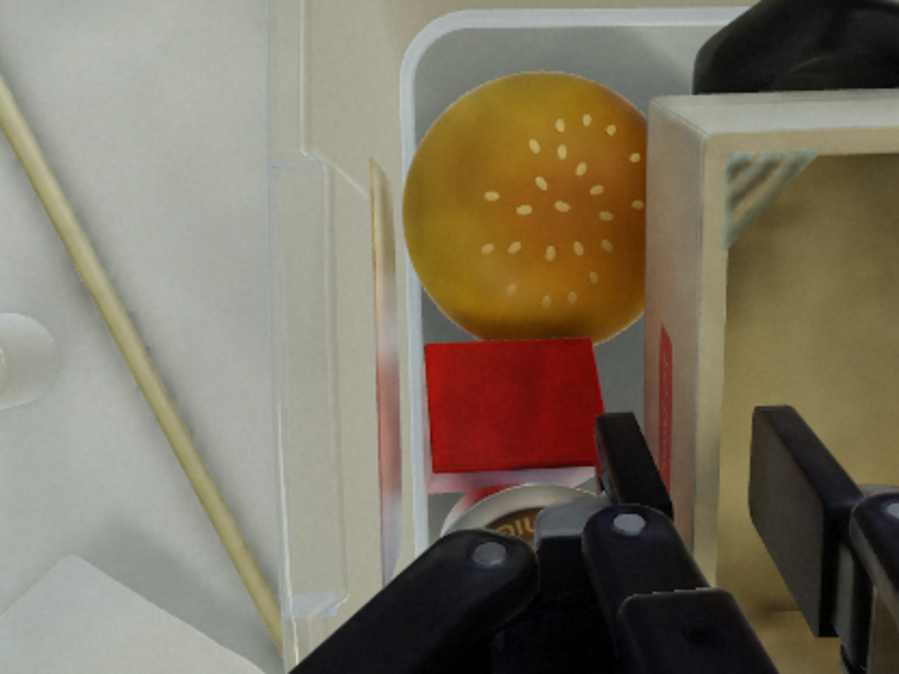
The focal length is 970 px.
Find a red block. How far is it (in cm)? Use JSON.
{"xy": [552, 402], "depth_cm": 21.8}
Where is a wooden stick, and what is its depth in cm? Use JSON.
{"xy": [42, 184], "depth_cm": 23.6}
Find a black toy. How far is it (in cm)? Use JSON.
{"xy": [830, 24], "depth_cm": 20.2}
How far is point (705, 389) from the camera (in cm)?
16.2
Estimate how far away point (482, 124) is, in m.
0.232
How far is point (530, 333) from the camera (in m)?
0.236
